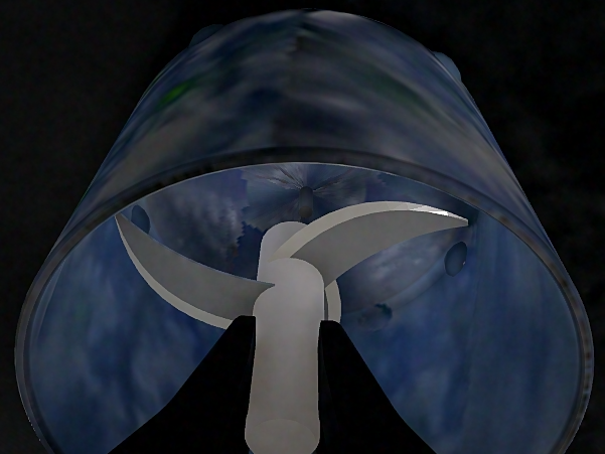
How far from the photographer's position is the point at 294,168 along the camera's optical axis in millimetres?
160

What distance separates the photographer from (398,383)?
0.526 ft

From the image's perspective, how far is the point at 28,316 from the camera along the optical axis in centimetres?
9.8

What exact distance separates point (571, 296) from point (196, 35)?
8.8cm

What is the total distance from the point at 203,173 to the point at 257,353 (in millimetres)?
39

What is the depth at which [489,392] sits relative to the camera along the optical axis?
0.137 meters

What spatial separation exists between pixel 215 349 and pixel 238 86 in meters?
0.040

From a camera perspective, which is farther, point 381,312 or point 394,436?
point 381,312

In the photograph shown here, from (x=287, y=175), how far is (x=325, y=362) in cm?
7.4

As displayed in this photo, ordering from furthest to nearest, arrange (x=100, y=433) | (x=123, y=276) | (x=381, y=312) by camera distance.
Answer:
1. (x=381, y=312)
2. (x=123, y=276)
3. (x=100, y=433)

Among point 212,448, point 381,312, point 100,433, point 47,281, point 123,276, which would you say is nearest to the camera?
point 212,448

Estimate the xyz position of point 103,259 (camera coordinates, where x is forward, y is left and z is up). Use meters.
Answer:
(0.142, 0.041, -0.007)

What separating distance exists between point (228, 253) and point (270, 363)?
0.224ft

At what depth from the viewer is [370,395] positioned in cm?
8.5

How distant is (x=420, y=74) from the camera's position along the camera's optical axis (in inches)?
4.74

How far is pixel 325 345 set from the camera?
0.329ft

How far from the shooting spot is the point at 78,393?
0.124m

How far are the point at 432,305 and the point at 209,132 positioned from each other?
0.313ft

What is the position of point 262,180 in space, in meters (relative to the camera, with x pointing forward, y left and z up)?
(0.162, 0.009, 0.011)

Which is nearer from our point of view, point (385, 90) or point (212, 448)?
point (212, 448)

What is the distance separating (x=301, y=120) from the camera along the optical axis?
92mm

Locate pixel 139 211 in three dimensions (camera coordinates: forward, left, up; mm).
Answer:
(164, 39, 4)

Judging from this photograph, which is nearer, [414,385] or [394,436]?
[394,436]
